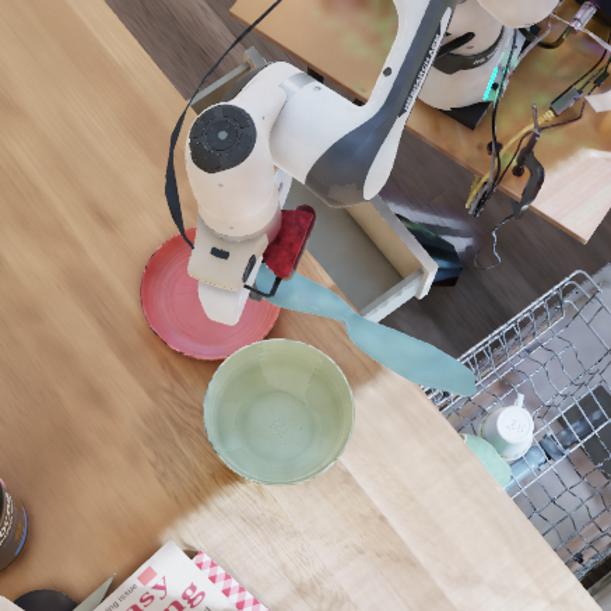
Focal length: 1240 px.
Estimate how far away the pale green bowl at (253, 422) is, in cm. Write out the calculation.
Real size ~ 19.5 cm
Opposite edges: (226, 359), (332, 465)
Size in the image = sqrt((332 - 226)**2 + (465 - 359)**2) = 150 px
Depth = focal length * real size / size in the image = 1240 * 19.5 / 150 = 161.2 cm
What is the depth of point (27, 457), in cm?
165.7
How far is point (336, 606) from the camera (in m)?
1.614
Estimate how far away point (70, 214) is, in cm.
175.0
